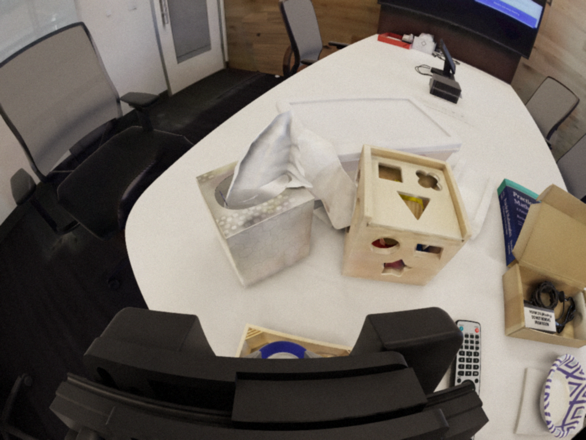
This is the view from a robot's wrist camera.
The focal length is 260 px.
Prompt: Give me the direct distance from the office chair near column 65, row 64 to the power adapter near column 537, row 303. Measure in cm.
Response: 157.8

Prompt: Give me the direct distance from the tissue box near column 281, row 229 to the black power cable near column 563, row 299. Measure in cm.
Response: 59.1

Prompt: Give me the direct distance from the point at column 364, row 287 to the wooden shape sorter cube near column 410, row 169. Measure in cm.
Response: 18.6

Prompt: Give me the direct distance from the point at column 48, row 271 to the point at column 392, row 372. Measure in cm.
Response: 192.5

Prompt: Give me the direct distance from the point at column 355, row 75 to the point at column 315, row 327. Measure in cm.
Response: 95.6

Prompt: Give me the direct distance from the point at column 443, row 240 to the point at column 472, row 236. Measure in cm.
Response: 22.2

